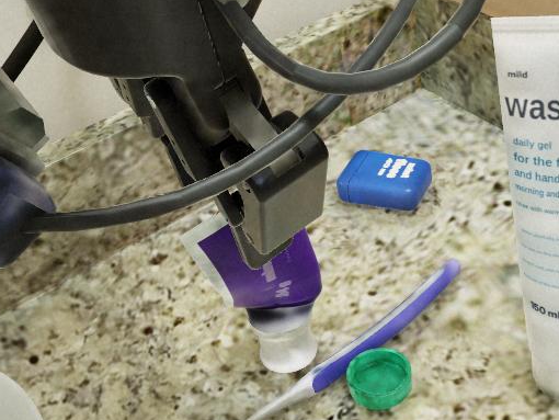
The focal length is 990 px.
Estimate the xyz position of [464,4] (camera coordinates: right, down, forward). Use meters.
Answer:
(0.043, -0.048, 0.227)

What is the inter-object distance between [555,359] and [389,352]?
0.279ft

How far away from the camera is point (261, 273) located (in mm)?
448

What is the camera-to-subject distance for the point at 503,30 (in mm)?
361

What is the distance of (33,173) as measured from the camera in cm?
22.9

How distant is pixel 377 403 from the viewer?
47.1 cm

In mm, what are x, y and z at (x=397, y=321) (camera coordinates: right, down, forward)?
(60, 57, 506)

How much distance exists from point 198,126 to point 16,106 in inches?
4.22

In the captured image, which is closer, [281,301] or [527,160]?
[527,160]

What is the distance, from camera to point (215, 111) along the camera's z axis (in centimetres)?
30.8

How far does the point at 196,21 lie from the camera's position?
0.284 m

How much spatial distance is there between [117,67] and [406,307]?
0.263 meters

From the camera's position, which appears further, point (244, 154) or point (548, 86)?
point (548, 86)

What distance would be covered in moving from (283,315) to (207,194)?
10.64 inches

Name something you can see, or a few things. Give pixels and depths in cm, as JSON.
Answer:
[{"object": "blue dental floss box", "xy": [400, 174], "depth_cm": 59.1}]

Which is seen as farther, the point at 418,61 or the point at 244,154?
the point at 244,154

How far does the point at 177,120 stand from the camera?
0.330 m

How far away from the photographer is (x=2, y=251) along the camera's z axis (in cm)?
21.9
